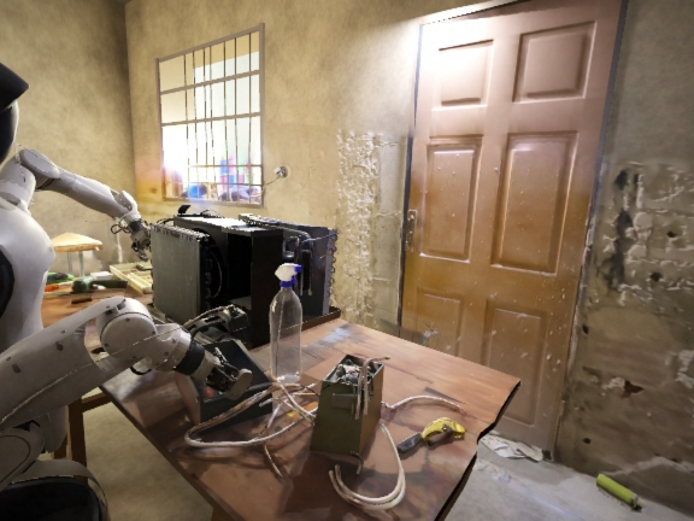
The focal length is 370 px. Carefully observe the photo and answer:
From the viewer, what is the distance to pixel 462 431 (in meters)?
0.750

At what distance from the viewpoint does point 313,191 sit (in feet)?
7.990

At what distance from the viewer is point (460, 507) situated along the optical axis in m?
1.457

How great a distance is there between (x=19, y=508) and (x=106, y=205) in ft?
3.171

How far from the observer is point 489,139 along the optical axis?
1.721 metres

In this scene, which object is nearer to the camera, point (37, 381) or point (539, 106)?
point (37, 381)

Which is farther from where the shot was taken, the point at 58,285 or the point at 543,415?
the point at 543,415

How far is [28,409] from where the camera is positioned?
49.1cm

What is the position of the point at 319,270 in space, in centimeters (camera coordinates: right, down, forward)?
(-9.6, 3.7, 135.2)

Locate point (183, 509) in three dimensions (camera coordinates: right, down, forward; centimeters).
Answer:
(-62.1, 95.1, 141.3)

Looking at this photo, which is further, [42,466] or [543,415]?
[543,415]

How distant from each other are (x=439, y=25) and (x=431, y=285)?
1.312 meters

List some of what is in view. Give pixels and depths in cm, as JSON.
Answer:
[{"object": "clear spray bottle", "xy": [290, 350], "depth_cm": 89.9}, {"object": "yellow green tube", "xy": [612, 485], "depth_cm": 151.2}, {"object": "metal box", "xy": [335, 421], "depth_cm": 68.2}, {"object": "brown door", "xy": [492, 220], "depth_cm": 176.0}, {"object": "white rag", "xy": [511, 448], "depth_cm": 178.8}]

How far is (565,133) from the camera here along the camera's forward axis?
1.543 meters

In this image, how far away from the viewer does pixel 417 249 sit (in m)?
2.019

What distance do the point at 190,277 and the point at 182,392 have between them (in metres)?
0.396

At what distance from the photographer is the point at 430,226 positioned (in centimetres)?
195.9

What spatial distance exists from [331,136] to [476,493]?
201.5 centimetres
